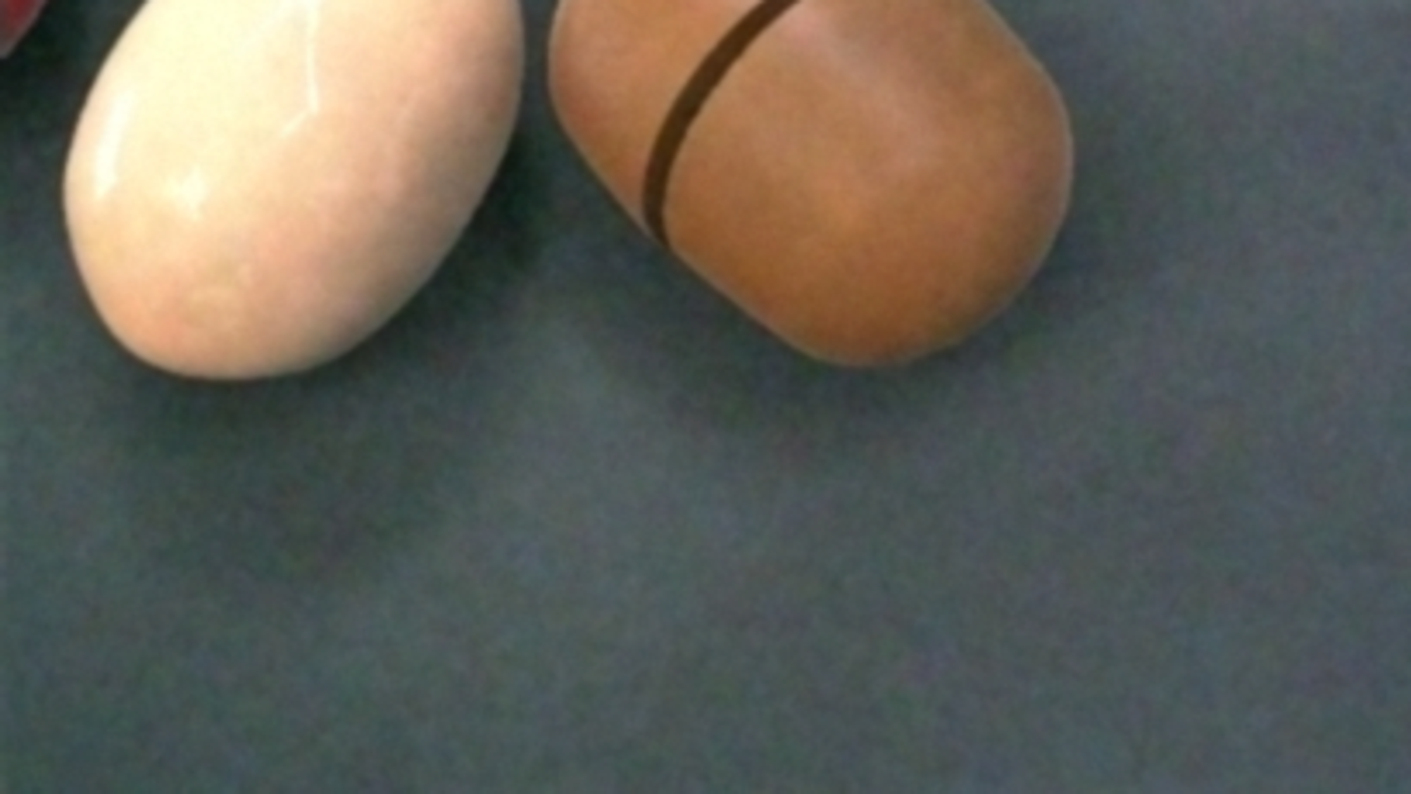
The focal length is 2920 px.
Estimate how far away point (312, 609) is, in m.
0.32
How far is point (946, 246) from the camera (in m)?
0.30
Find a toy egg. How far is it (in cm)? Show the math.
Position in the image: (232, 167)
Edge pixels: (134, 19), (458, 235)
Apparent span = √((458 - 134)² + (235 - 19)²) = 389 px
Real span ≈ 4.1 cm
Distance from the camera = focal length · real span / apparent span = 2920 · 4.1 / 389 = 30.8 cm
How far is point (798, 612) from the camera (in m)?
0.32
